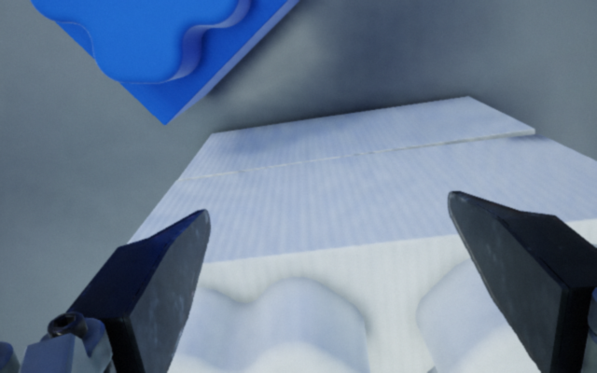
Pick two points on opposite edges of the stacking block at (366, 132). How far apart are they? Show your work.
Real span: about 29.6 cm
Endpoints: (195, 156), (505, 114)
Apparent span = sqrt((505 - 195)^2 + (156 - 114)^2) = 313 px
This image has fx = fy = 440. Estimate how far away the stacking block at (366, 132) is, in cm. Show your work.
Distance from the camera = focal length * real span / apparent span = 440 * 29.6 / 313 = 41.6 cm
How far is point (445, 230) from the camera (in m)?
0.225
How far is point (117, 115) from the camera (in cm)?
50.4
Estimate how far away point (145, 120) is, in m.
0.506
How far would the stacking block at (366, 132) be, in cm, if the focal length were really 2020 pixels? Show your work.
Distance from the camera = focal length * real span / apparent span = 2020 * 29.6 / 313 = 191.0 cm
